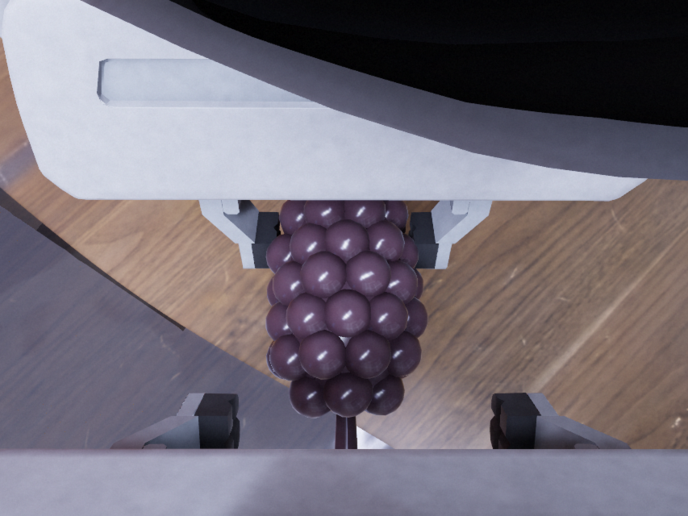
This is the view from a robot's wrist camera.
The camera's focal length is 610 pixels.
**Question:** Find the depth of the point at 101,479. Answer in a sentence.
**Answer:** The camera sees the point at 101,479 at a depth of 125 millimeters.

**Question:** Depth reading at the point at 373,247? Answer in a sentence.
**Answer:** Looking through the camera, the point at 373,247 is about 221 millimeters away.

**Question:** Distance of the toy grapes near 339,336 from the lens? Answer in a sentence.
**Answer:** Looking through the camera, the toy grapes near 339,336 are about 213 millimeters away.

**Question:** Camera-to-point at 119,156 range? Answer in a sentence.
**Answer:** The distance between the camera and the point at 119,156 comes out to 193 millimeters.

